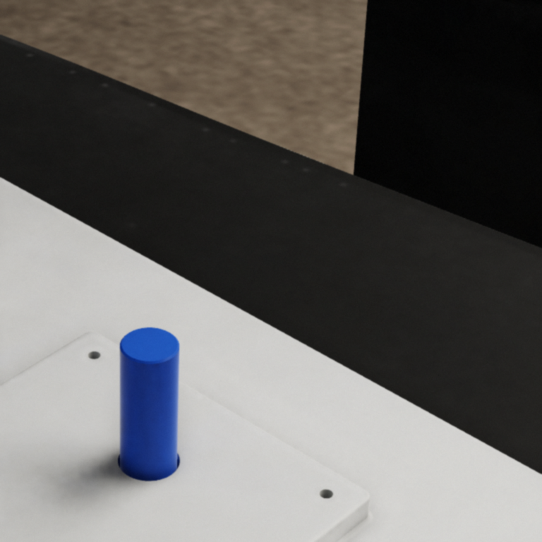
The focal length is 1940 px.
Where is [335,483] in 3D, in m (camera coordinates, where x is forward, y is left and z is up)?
(0.540, -0.018, -0.059)

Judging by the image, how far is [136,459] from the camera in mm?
535

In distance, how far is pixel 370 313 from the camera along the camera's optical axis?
632mm

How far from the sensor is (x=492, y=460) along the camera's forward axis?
0.564m

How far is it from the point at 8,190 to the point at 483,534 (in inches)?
8.84

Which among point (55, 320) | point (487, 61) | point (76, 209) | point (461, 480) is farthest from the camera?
point (487, 61)

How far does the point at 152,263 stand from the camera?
63.8 cm

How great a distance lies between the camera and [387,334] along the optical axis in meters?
0.623

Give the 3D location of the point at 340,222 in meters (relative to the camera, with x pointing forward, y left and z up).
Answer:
(0.675, -0.024, 0.017)

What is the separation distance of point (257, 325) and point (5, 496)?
4.58 inches

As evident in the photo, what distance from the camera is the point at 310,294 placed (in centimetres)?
63.9

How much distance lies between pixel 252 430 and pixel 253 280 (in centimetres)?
9.7

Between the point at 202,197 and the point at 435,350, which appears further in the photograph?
the point at 202,197

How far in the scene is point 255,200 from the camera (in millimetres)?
684

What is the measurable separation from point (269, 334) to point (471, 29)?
27.8cm

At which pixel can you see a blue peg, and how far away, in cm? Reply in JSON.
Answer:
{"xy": [155, 450], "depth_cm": 53.3}

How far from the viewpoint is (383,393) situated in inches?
23.13

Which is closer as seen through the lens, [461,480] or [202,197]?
[461,480]
